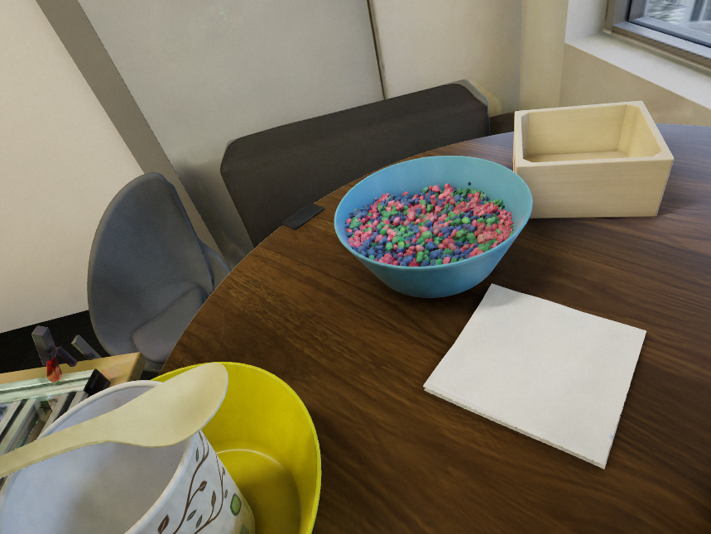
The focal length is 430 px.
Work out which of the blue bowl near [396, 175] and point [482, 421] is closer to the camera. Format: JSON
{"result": "point [482, 421]"}
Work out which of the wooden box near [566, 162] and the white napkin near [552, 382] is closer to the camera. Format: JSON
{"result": "white napkin"}
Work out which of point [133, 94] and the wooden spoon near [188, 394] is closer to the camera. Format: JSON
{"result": "wooden spoon near [188, 394]"}
